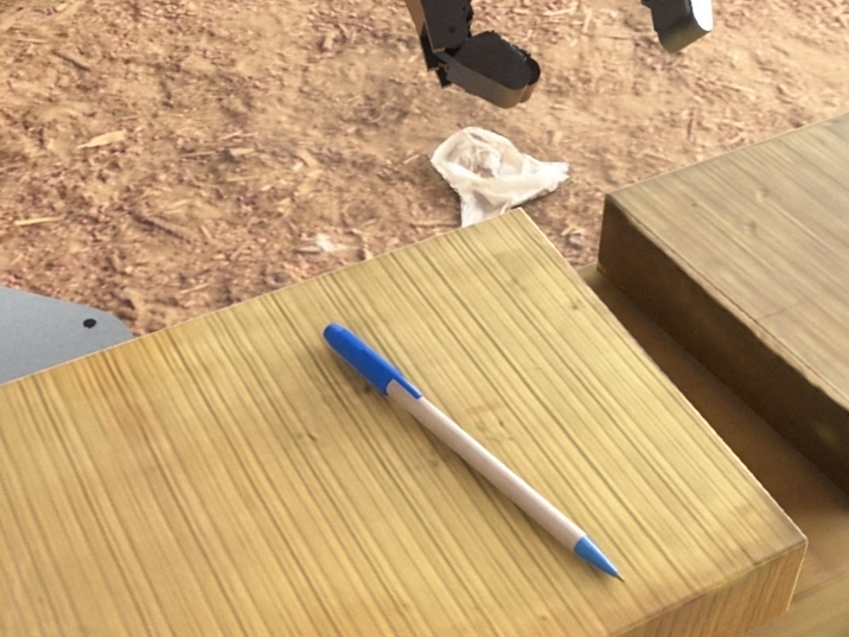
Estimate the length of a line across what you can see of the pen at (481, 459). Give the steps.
Real size ≈ 11.0 cm
Endpoints: (391, 382), (624, 582)
Size in the image = √((624 − 391)² + (582 − 382)²) = 307 px
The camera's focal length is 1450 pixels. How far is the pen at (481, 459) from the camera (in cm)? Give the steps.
Depth = focal length × real size / size in the image = 1450 × 11.0 / 307 = 52.0 cm
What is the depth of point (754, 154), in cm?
65.7
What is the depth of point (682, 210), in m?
0.620
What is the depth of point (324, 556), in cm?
47.4
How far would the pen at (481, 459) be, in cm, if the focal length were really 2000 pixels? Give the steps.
Depth = focal length × real size / size in the image = 2000 × 11.0 / 307 = 71.7 cm
